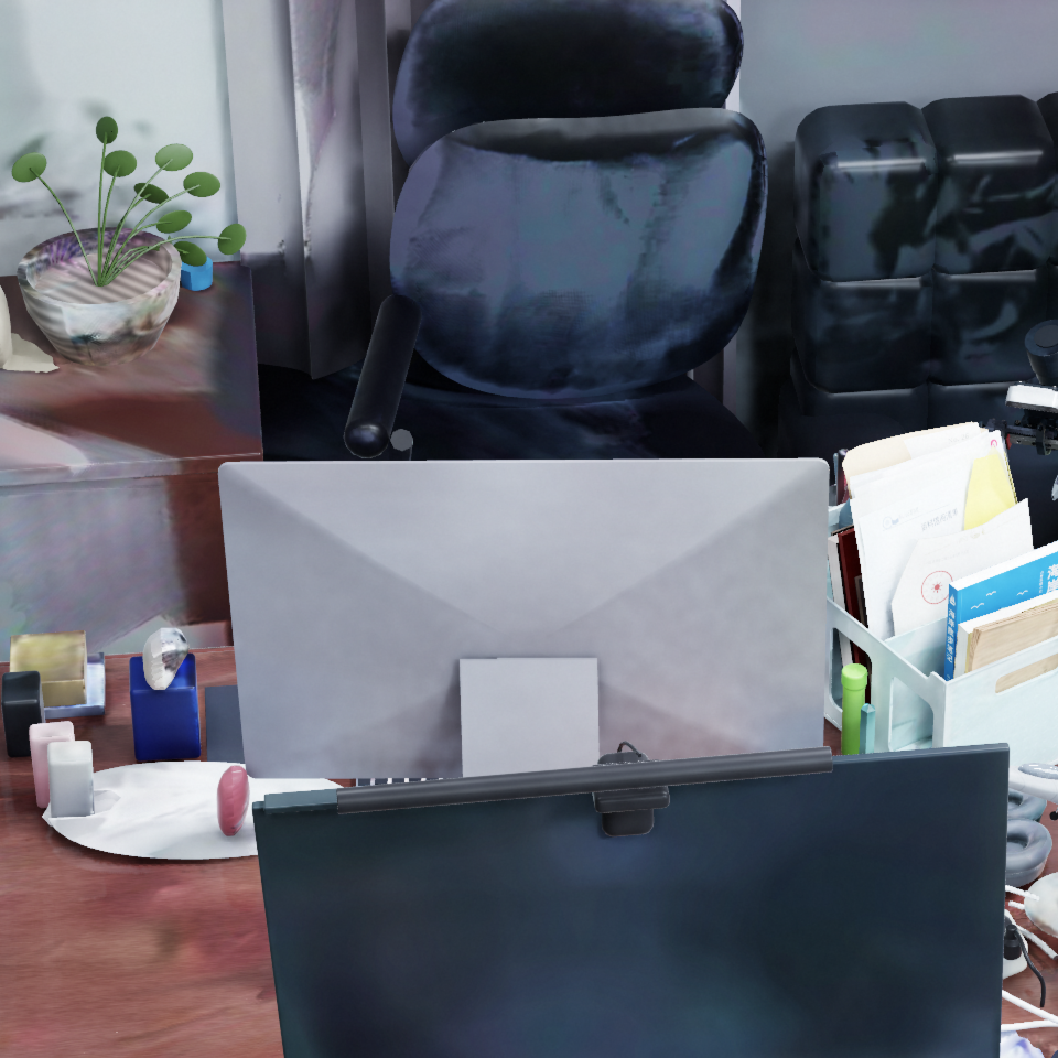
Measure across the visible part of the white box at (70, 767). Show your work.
Actual size: about 9.0 cm
Edges: (69, 741), (72, 816)
Size in pixels = sqrt((72 - 69)^2 + (816 - 741)^2) = 75 px
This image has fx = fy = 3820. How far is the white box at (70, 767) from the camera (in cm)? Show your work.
Depth = focal length * actual size / size in pixels = 3820 * 9.0 / 75 = 458.4 cm
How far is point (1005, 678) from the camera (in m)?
4.344
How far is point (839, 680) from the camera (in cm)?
454.8
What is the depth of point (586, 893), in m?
3.663
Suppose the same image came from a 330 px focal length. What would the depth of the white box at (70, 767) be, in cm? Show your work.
Depth = focal length * actual size / size in pixels = 330 * 9.0 / 75 = 39.6 cm
